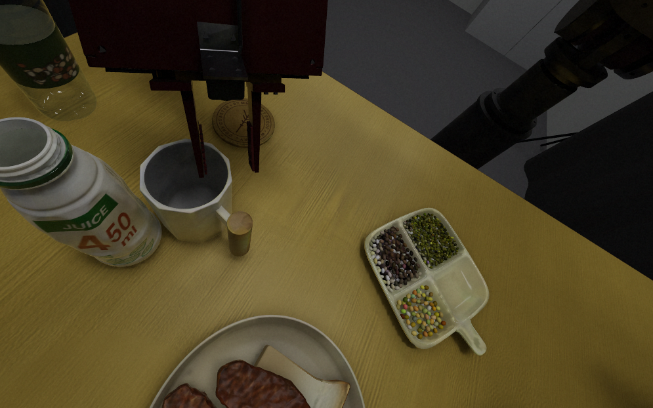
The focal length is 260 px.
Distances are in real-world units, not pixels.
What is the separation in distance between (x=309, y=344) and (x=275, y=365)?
4.9 centimetres

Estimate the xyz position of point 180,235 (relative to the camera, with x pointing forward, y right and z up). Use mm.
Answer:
(299, -168, -34)

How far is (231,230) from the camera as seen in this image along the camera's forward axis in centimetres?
23.9

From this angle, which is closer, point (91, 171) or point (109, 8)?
point (109, 8)

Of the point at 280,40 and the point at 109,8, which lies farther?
the point at 280,40

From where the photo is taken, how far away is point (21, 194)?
0.475ft

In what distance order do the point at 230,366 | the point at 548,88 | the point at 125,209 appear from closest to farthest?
the point at 125,209, the point at 230,366, the point at 548,88

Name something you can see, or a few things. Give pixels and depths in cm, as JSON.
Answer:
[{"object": "clear water bottle", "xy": [0, 2], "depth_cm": 19.8}, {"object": "white mug", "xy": [196, 203], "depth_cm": 33.6}, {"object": "white juice bottle", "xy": [53, 203], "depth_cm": 15.5}, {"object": "white divided tray", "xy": [461, 285], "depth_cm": 41.9}]

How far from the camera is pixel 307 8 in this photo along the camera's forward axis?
0.183 metres

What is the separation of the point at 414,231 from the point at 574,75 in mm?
476

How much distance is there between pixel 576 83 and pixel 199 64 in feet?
2.321

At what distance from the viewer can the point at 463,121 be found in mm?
727

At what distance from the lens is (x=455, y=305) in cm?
40.3

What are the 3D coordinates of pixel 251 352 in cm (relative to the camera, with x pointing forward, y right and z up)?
(29.9, -8.3, -16.0)

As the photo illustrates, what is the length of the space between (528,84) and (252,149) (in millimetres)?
671

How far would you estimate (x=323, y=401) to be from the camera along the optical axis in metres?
0.287

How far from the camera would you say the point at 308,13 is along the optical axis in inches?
7.27

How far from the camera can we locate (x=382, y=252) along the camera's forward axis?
1.281 feet
